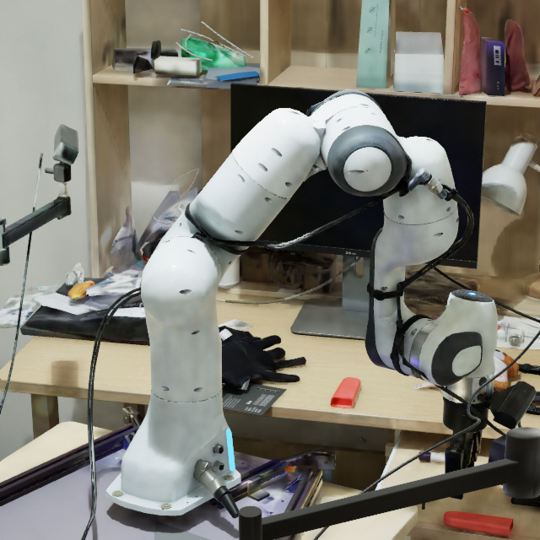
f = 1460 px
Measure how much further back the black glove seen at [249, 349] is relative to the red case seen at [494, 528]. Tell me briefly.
Just about 48 centimetres.
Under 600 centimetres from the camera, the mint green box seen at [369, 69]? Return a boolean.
True
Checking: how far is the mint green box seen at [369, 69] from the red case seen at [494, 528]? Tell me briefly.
It's about 111 centimetres.
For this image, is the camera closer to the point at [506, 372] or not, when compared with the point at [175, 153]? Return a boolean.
True
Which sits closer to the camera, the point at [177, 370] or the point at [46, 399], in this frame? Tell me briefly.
I'd say the point at [177, 370].
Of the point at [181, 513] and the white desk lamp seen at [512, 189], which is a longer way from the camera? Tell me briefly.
That would be the white desk lamp seen at [512, 189].
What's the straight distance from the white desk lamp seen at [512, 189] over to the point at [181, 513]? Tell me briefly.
approx 127 centimetres
